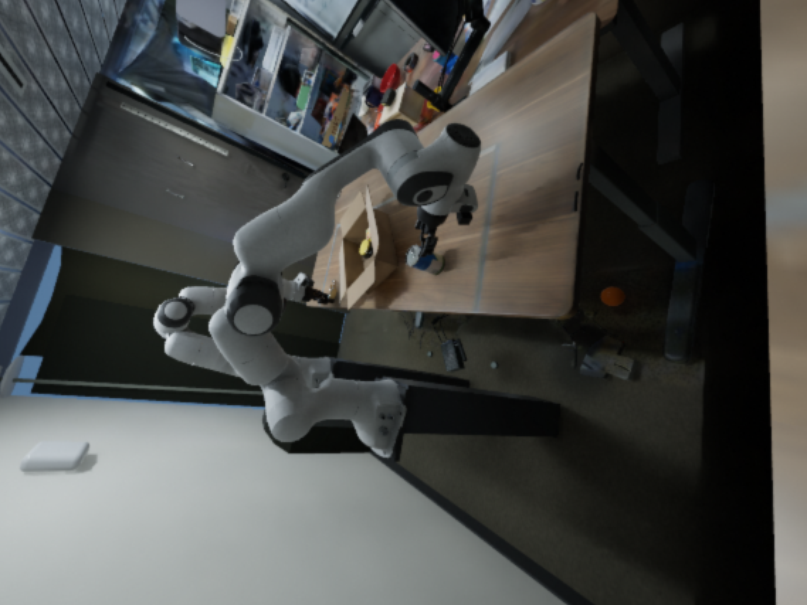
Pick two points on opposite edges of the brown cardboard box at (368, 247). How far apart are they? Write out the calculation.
True span ≈ 38.9 cm
Opposite edges: (368, 191), (368, 292)
Span in the image = 292 − 191 = 101 px
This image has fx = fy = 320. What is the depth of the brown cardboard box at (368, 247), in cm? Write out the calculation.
Depth = focal length × true span / span in the image = 320 × 38.9 / 101 = 123.2 cm
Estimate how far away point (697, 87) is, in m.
1.26
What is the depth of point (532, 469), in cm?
141.4
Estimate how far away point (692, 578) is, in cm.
95.8
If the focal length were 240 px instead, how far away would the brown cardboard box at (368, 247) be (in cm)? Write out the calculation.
Depth = focal length × true span / span in the image = 240 × 38.9 / 101 = 92.4 cm
